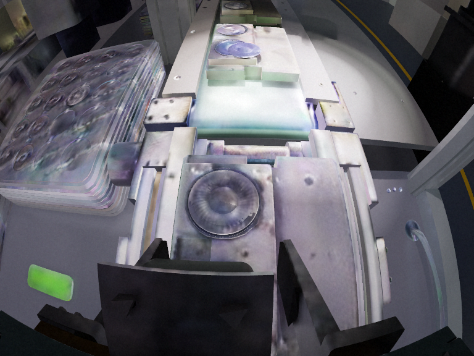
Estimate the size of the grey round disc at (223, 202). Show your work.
Real span: about 4.5 cm
Opposite edges: (188, 202), (259, 202)
Apparent span = 259 - 188 = 71 px
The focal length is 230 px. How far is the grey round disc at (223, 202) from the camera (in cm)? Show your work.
Distance from the camera = focal length * real span / apparent span = 230 * 4.5 / 71 = 14.6 cm
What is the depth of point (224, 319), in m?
0.026
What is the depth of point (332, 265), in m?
0.131
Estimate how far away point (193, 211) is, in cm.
13.7
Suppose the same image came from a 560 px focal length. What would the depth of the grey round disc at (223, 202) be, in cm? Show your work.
Distance from the camera = focal length * real span / apparent span = 560 * 4.5 / 71 = 35.5 cm
